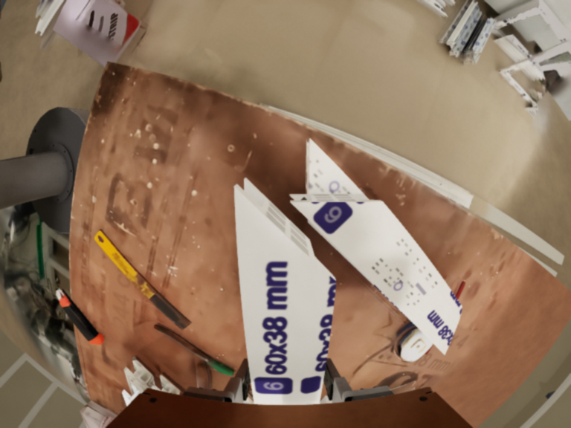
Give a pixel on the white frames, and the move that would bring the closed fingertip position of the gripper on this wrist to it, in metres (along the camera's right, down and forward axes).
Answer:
(520,58), offset (1.414, -1.064, 0.662)

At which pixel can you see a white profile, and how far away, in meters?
[282,348], 0.150 meters

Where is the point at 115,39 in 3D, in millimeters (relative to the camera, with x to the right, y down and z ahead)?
(-726, -748, 724)

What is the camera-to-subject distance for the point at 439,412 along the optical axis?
75 millimetres

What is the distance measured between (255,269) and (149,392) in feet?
0.304

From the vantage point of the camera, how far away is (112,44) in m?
0.731

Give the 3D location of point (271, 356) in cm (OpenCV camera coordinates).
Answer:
(-0.9, 9.6, 15.2)

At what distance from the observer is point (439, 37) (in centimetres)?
86.6

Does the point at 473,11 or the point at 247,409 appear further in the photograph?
the point at 473,11

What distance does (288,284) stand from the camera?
13.7cm

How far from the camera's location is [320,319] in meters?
0.145

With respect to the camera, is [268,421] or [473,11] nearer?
[268,421]

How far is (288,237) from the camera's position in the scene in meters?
0.132

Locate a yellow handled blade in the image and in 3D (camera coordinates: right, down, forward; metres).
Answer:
(123, 264), at (-0.220, 0.068, 0.292)

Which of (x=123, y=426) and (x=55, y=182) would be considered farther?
(x=55, y=182)

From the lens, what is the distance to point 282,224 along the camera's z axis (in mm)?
143

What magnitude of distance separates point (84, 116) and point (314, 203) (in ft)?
3.364

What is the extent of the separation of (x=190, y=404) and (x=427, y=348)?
14.62 inches

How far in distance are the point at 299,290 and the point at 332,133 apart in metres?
0.972

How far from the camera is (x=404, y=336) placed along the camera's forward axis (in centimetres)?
32.0
